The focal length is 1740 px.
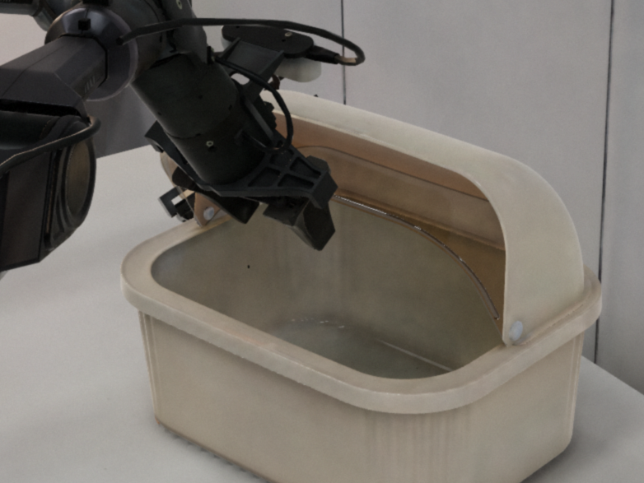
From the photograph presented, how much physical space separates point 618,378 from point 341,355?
24.4 cm

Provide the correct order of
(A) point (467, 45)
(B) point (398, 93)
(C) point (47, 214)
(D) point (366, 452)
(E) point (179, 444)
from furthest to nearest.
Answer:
(B) point (398, 93), (A) point (467, 45), (E) point (179, 444), (D) point (366, 452), (C) point (47, 214)

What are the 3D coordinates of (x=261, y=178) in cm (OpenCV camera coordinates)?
(-4.2, -4.3, 120.6)

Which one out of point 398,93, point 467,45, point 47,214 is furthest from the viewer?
point 398,93

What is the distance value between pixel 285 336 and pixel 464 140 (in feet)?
0.851

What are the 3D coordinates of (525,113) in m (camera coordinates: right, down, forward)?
(0.179, -0.113, 1.542)

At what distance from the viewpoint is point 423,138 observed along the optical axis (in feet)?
4.210

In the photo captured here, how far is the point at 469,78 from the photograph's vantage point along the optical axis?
1.602 metres

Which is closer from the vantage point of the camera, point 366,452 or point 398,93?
point 366,452

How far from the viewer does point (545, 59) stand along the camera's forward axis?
58.91 inches

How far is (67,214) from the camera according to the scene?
87.7 centimetres

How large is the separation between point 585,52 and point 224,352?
0.401 m

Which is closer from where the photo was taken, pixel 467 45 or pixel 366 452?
pixel 366 452

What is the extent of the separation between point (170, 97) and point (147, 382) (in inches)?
16.24

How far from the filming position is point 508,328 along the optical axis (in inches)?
49.00

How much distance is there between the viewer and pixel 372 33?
1.724 metres

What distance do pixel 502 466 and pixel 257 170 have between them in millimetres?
296

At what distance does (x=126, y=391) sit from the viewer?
147.6 cm

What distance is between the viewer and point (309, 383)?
123.4 cm

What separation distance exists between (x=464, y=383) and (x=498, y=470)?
0.384ft

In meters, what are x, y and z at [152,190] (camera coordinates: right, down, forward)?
(-0.179, -0.054, 1.844)

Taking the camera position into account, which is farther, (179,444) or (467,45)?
(467,45)

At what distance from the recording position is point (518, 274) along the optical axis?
1.238m
